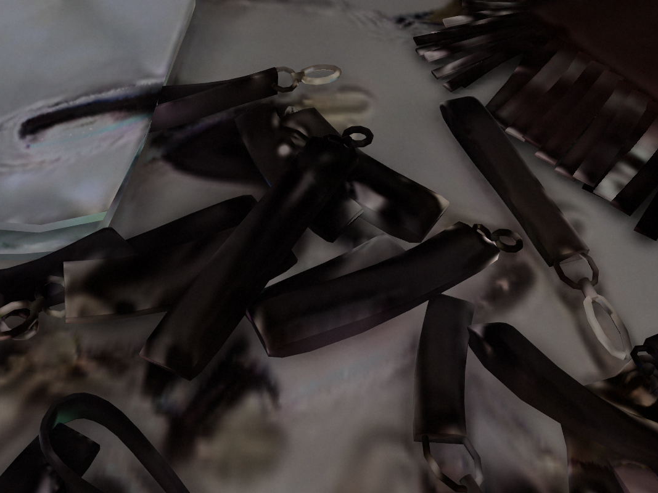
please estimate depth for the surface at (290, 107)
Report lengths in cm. Depth: 58.1 cm.
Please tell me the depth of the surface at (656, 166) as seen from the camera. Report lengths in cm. Estimated at 56.3 cm.
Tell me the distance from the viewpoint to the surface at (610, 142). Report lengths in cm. It's about 57.5 cm away.
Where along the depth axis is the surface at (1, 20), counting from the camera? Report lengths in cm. The camera is 59.6 cm from the surface at (1, 20).
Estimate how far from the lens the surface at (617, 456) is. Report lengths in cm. That's 43.6 cm.
